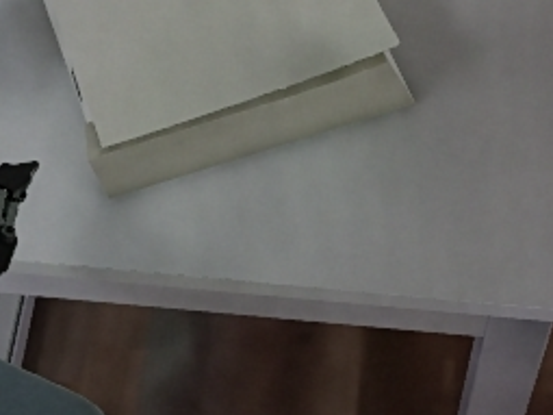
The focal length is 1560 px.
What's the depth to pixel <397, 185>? 122cm
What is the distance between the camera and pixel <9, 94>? 128cm
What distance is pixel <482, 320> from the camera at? 121cm
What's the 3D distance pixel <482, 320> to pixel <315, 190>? 16cm
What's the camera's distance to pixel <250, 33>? 121cm
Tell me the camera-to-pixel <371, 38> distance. 120cm
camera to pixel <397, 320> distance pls 122cm
